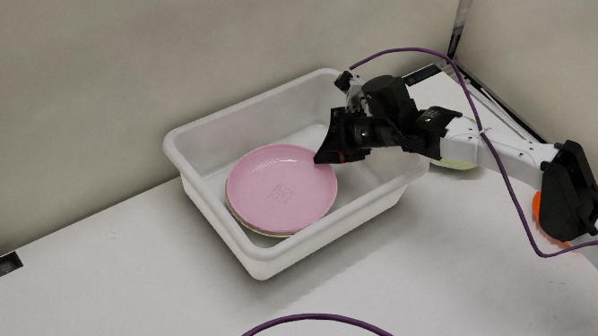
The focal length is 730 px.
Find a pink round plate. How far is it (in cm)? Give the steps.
Position in the image: (283, 199)
Edges: (227, 187), (336, 187)
Size in the image = 336 − 227 = 109 px
Physical size ≈ 19.8 cm
Distance = focal length × physical size ÷ size in the image = 730 × 19.8 ÷ 109 = 132.6 cm
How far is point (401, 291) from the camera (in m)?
1.271
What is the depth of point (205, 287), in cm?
122.0
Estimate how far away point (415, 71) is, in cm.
169.5
